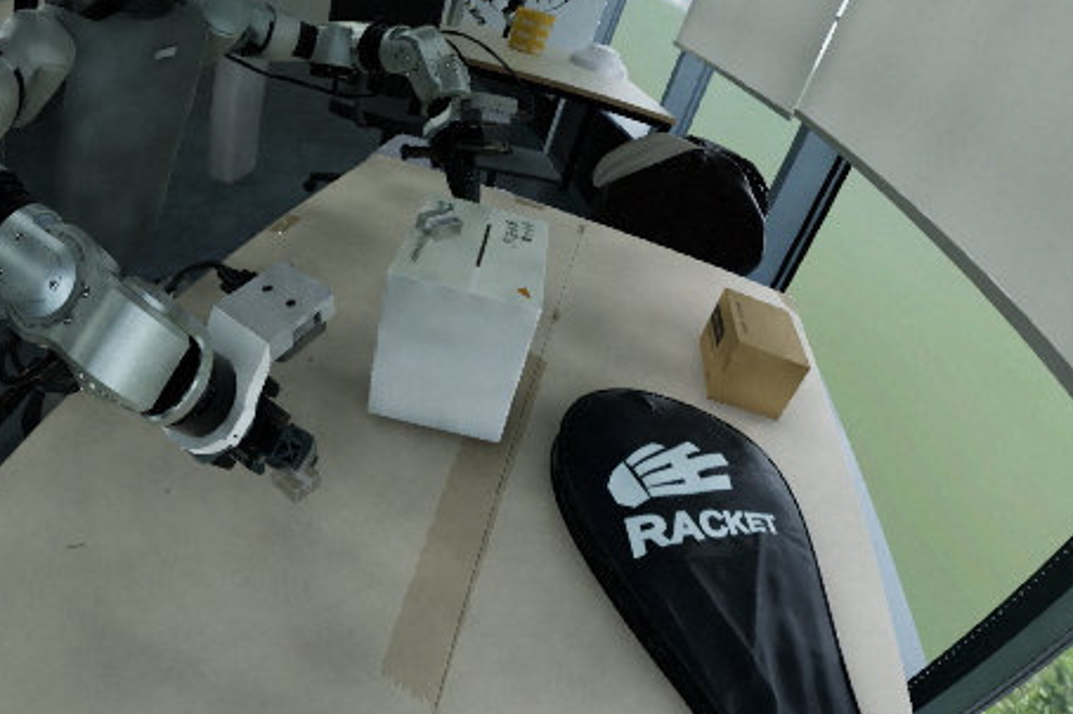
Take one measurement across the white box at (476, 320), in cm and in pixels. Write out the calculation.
Real size ≈ 12.0 cm
Opposite edges: (383, 297), (533, 335)
Size in pixels = sqrt((533 - 383)^2 + (335 - 297)^2) = 155 px
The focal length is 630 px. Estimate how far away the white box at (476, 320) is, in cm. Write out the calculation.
Depth = focal length * real size / size in pixels = 630 * 12.0 / 155 = 48.8 cm
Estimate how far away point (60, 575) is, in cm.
29.4
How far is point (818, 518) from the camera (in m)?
0.623
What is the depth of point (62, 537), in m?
0.313
